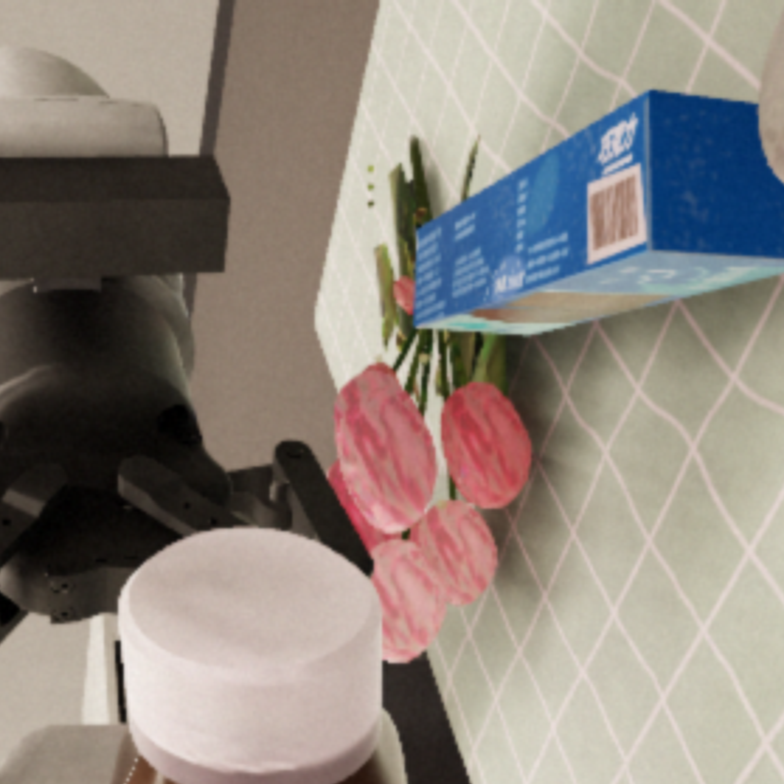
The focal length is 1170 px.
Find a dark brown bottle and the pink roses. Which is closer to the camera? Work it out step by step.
Dark brown bottle: pixel (231, 720), depth ≈ 15.1 cm
Pink roses: pixel (476, 434), depth ≈ 52.4 cm
Compare the depths: 15.1 < 52.4
Closer: dark brown bottle
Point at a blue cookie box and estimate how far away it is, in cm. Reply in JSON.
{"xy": [605, 248], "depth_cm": 36.9}
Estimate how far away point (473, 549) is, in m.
0.57
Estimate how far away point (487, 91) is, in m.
0.62
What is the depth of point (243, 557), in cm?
17.1
